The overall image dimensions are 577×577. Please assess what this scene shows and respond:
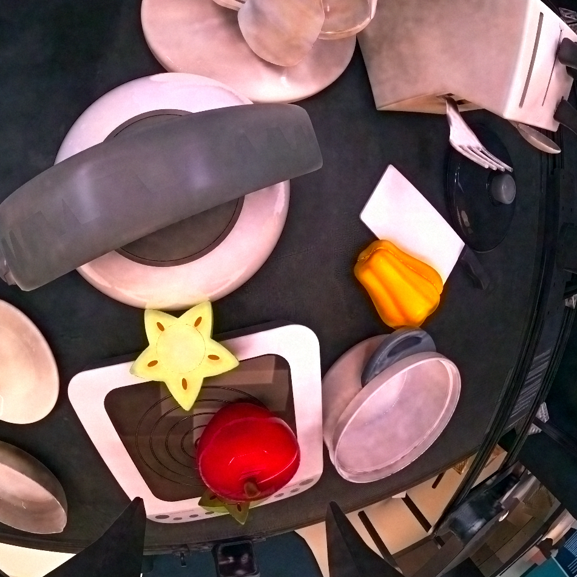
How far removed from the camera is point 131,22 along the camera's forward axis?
0.118m

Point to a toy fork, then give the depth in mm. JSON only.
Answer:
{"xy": [467, 143], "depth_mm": 130}

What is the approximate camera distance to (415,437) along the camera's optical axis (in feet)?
0.772

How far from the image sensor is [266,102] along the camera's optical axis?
0.510ft

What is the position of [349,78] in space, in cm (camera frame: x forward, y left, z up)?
(17.4, -4.6, 14.2)

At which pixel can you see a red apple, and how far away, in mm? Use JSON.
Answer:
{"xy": [253, 430], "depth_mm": 132}

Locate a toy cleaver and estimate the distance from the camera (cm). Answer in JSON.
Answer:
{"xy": [406, 217], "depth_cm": 21.2}

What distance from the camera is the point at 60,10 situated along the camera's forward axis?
96 millimetres

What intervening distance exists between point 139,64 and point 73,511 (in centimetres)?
37.9

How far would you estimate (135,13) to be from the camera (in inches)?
4.59

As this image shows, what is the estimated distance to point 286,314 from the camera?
0.673ft

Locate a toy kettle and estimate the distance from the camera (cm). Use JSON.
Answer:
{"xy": [32, 234], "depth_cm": 4.6}

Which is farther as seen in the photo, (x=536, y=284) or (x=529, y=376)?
(x=529, y=376)

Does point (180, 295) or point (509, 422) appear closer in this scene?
point (180, 295)

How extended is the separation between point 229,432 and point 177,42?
0.207m

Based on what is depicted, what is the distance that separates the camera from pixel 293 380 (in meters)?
0.181

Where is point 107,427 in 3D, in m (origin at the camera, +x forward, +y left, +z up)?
(0.148, 0.107, -0.084)

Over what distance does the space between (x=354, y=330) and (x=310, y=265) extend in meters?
0.065

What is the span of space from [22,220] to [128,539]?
0.350 feet

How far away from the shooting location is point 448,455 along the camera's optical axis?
1.188 feet

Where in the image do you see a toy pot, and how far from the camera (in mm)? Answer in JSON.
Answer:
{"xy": [404, 396], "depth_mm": 263}
